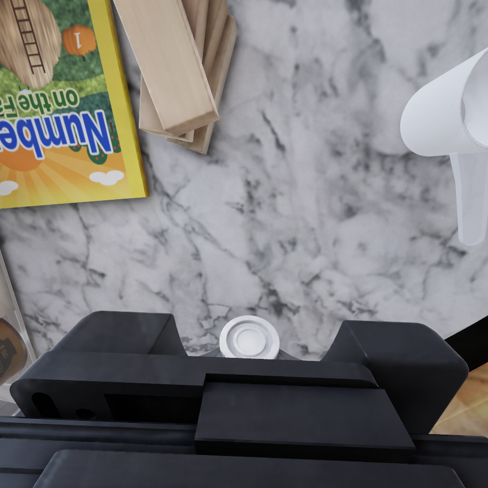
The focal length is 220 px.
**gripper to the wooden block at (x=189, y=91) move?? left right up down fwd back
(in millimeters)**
25 millimetres left, 150 millimetres up and 7 millimetres forward

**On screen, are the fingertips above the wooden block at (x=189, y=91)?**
no

